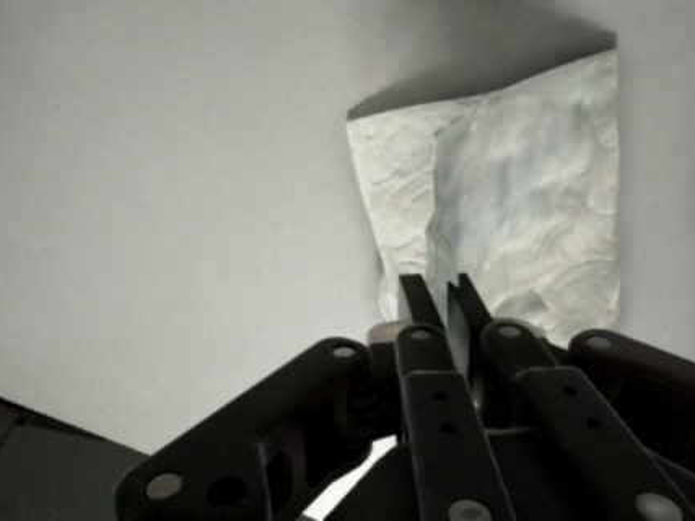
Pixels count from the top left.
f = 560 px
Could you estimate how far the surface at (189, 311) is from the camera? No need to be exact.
23 cm.
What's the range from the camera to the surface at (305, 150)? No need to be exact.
20 cm.
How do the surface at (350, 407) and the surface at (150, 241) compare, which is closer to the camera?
The surface at (350, 407).
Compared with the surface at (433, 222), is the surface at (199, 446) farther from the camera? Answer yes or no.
No.
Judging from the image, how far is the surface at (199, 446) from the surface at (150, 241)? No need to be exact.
14 cm.
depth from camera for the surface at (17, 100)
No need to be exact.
19 cm.
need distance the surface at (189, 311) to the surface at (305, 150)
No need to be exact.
8 cm.
